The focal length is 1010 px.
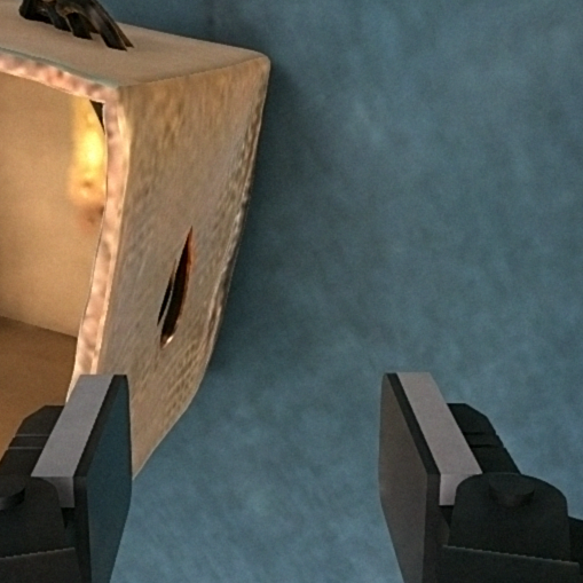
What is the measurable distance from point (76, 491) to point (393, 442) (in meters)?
0.048

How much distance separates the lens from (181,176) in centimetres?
25.6

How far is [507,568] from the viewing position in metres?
0.090

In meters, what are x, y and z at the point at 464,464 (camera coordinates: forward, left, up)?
(0.123, -0.021, -0.021)

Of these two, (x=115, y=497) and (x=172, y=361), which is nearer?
(x=115, y=497)

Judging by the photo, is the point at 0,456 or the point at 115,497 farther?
the point at 0,456

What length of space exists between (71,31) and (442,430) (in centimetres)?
18.4

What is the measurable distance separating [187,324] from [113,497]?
18.5 cm

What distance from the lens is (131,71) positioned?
0.751 ft

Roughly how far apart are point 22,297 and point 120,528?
0.869ft

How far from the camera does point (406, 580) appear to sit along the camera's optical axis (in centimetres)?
13.6

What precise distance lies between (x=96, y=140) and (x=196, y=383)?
96mm

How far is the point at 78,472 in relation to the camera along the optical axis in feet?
0.393

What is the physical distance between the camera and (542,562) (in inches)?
3.58

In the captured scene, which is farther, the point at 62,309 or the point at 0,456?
the point at 62,309

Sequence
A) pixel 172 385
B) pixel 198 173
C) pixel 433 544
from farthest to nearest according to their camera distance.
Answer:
pixel 172 385, pixel 198 173, pixel 433 544

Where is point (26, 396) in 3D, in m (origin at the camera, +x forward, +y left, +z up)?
(0.345, 0.091, -0.036)

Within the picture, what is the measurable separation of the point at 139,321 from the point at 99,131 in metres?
0.131

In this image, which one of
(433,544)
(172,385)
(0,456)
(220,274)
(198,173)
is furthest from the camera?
(220,274)

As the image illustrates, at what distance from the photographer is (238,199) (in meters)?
0.352

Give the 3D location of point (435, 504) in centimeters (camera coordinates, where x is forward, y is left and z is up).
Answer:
(12.2, -1.7, -2.5)

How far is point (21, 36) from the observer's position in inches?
10.06

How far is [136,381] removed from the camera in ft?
0.915
